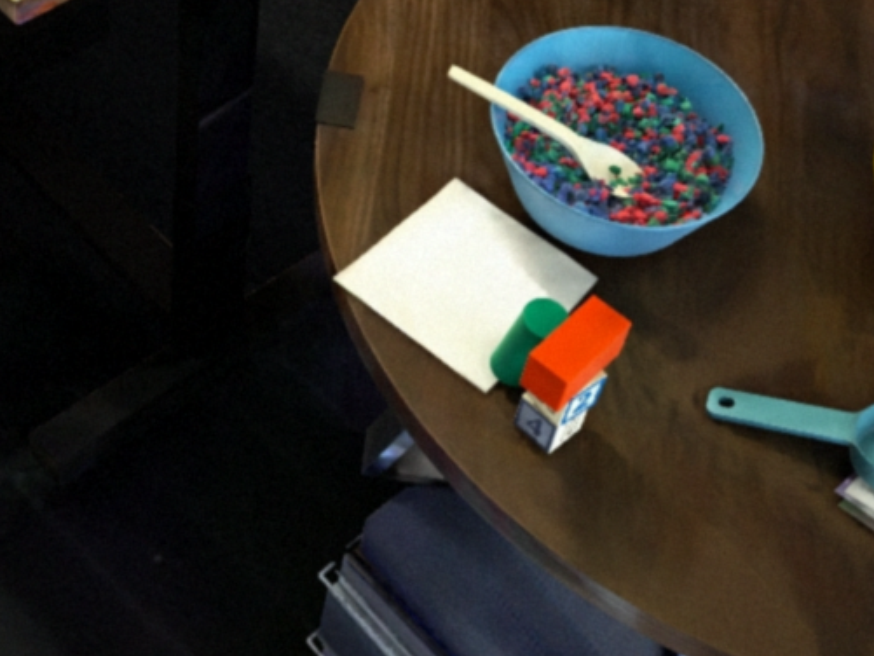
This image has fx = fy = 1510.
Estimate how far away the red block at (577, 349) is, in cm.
84.6
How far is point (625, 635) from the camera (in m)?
1.315
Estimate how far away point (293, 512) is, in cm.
205.5
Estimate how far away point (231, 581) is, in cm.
198.8
